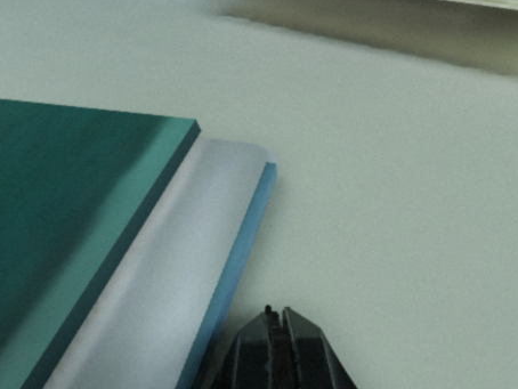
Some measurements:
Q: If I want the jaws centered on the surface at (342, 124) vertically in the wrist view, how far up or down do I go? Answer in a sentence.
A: Moving 5.5cm up aligns it.
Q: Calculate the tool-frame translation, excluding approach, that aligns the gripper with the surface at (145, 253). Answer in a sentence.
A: Shift 4.4cm left and 1.7cm up.
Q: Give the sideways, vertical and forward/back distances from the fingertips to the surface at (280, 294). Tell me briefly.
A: About 0.1cm right, 0.2cm up and 0.8cm forward.
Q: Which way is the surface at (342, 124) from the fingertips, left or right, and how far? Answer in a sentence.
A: I'd say 3.5cm right.
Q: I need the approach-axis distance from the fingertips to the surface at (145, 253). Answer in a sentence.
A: It's 1.0cm.
